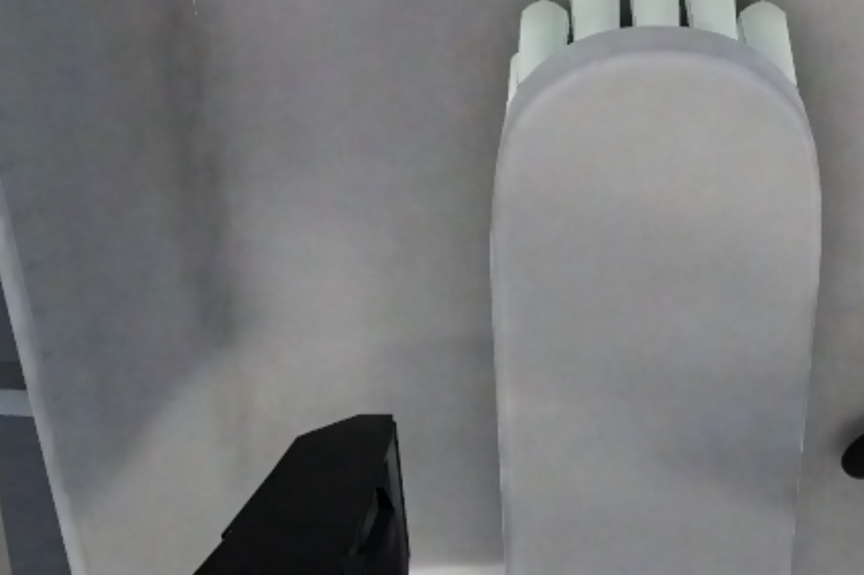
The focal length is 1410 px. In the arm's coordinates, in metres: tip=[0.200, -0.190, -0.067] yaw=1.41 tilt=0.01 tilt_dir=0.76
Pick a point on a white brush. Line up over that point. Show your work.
White brush: pixel (669, 413)
Where the gripper would land: (646, 466)
Gap right in the picture ≈ 0.003 m
Gap up in the picture ≈ 0.008 m
Picture right, in the arm's axes = (cos(yaw), sin(yaw)) = (cos(1.41), sin(1.41)) = (0.160, 0.987)
Picture up, in the arm's axes = (-sin(yaw), cos(yaw)) = (-0.987, 0.160)
Move = gap right · picture right + gap up · picture up = 0.003 · (0.160, 0.987) + 0.008 · (-0.987, 0.160) = (-0.007, 0.004) m
New position = tip + move = (0.200, -0.190) + (-0.007, 0.004) = (0.193, -0.186) m
Length of the move = √((-0.007)² + 0.004²) = 0.008 m
Lined up before moving (within 0.02 m)? 0.008 < 0.02, so yes
